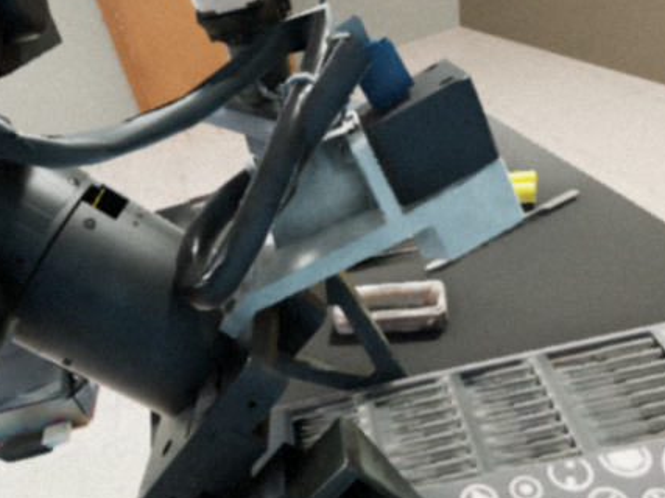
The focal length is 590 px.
Q: What depth would a depth sensor at the camera report for the black usb cable at (25, 442)? Give it in meters. Format: JSON
A: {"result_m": 0.298}
Q: How do point (514, 417) and point (229, 81) compare, which is closer to the camera? Format: JSON
A: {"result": "point (229, 81)"}
Q: depth of point (371, 125)
Give it in meters. Format: JSON
A: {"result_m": 0.161}
Q: How far is point (225, 425) from the black usb cable at (25, 442)? Give it in meters. Format: JSON
A: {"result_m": 0.207}
Q: Find the depth of point (489, 327). Give it in meters. Format: JSON
A: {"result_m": 0.321}
Q: What distance separates point (457, 425) from the camera? Give it in meters. Format: JSON
A: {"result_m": 0.243}
Q: Check whether the distance from the camera to point (609, 199) exceeds 0.2 m. Format: JSON
A: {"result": true}
Q: Estimate depth: point (225, 425). Give it in meters. Format: JSON
A: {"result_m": 0.151}
